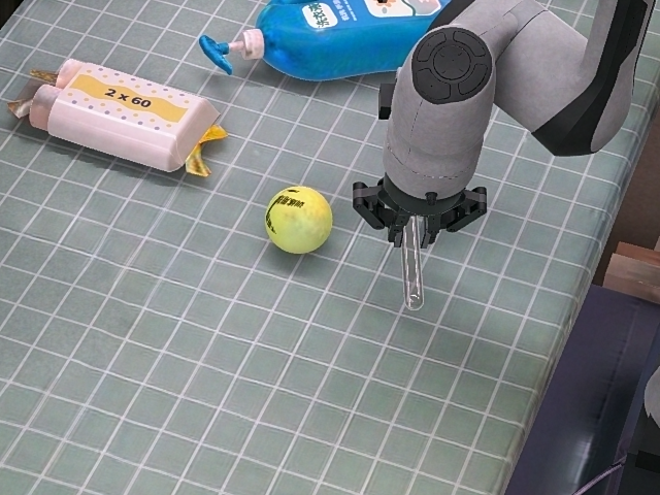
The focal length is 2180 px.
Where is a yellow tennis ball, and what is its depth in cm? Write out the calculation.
Position in the image: (288, 225)
Opposite edges: (298, 186), (298, 253)
Size in the image = 253 − 186 = 67 px
Actual size ≈ 6.6 cm
Depth = focal length × actual size ÷ size in the image = 2180 × 6.6 ÷ 67 = 214.7 cm
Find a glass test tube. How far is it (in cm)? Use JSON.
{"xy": [411, 265], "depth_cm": 213.7}
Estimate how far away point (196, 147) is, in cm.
225.2
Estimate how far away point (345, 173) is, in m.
2.279
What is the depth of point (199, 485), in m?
1.943
